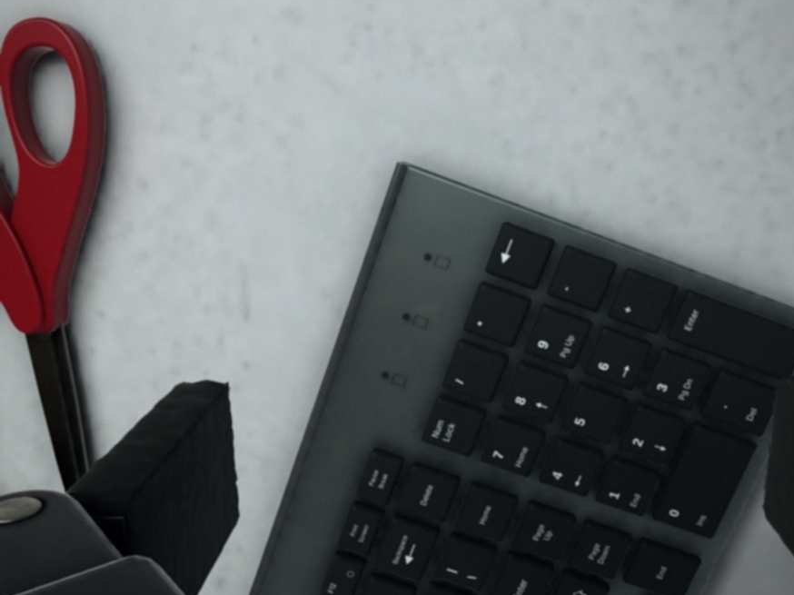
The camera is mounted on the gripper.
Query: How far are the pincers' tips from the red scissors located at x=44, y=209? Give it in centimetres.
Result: The red scissors located at x=44, y=209 is 18.6 cm away.
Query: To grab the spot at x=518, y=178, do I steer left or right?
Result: Right, judging by the image.
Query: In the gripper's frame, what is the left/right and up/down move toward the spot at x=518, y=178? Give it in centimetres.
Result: It's 1.1 cm right and 3.0 cm up.
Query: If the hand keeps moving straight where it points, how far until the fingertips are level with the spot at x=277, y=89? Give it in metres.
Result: Still 0.130 m.
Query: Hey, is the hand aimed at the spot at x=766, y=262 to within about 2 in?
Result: No.
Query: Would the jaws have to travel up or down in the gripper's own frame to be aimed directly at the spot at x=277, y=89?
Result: Move the gripper up.
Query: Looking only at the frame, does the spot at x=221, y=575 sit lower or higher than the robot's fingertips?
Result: The spot at x=221, y=575 is lower in the frame.
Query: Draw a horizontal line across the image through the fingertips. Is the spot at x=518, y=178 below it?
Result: No.
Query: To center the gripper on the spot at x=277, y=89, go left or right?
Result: Should be left.
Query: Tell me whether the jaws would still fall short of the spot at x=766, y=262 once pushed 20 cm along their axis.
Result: No.
